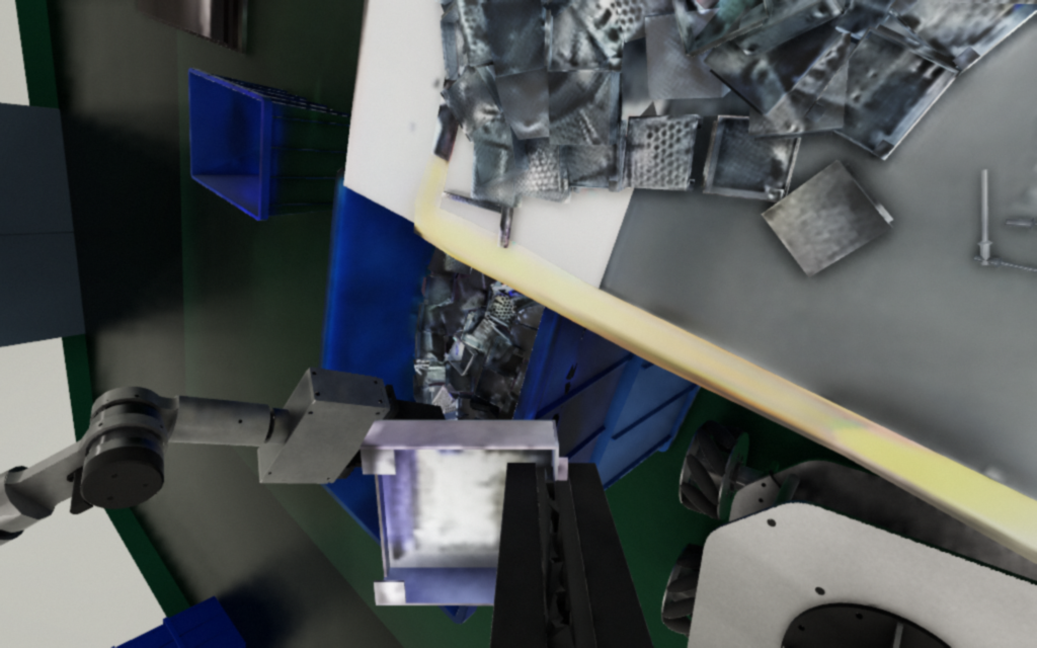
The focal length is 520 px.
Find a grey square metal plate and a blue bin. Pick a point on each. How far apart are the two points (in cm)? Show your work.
Grey square metal plate: at (832, 229), depth: about 26.3 cm
Blue bin: at (296, 162), depth: about 158.0 cm
Gap across the image: about 95.0 cm
Depth gap = 158.0 - 26.3 = 131.7 cm
Total distance = sqrt(gap across the image^2 + depth gap^2) = sqrt(95.0^2 + 131.7^2) = 162.4 cm
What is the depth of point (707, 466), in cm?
100.9
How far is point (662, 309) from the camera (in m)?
0.340
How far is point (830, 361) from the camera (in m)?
0.286
